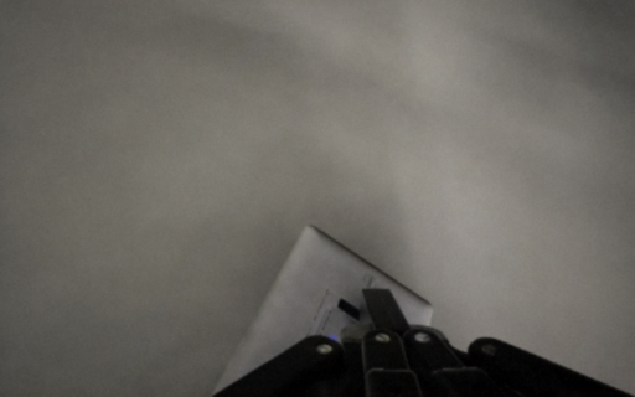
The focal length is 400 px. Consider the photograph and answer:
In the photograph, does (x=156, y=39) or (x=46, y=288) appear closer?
(x=46, y=288)

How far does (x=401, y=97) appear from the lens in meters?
0.280

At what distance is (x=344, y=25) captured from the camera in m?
0.295

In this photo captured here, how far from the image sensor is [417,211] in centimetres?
23.0

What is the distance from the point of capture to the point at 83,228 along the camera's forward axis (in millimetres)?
152

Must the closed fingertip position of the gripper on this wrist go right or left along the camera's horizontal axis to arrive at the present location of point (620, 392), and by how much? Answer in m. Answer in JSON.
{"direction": "right", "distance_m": 0.052}

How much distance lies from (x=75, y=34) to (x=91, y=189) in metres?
0.088

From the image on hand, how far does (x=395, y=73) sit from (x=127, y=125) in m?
0.190

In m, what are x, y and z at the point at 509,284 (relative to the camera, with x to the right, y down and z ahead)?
(0.111, 0.050, 0.231)

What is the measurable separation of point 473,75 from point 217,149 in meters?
0.245

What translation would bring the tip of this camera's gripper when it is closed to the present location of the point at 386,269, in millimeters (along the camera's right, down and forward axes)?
(11, -11, 33)

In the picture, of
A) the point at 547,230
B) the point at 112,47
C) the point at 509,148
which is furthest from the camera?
the point at 509,148

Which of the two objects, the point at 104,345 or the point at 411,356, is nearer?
the point at 411,356

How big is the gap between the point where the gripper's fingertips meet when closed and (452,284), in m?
0.067

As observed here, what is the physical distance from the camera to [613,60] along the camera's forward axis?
1.677ft

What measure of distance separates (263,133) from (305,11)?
124mm

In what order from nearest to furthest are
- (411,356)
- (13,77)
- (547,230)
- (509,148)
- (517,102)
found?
1. (411,356)
2. (13,77)
3. (547,230)
4. (509,148)
5. (517,102)

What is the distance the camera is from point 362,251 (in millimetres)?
200

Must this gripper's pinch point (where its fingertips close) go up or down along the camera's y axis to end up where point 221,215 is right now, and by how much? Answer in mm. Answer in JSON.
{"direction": "up", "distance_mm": 40}

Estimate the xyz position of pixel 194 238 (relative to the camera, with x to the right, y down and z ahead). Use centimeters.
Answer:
(-5.2, 1.7, 16.8)

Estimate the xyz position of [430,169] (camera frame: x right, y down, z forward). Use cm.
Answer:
(7.2, -1.9, 25.4)

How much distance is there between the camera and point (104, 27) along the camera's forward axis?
0.668 feet

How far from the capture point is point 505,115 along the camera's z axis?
12.85 inches

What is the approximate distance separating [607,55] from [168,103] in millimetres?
563

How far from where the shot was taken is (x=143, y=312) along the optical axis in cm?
14.6

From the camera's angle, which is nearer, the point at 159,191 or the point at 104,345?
the point at 104,345

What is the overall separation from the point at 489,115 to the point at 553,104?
106 mm
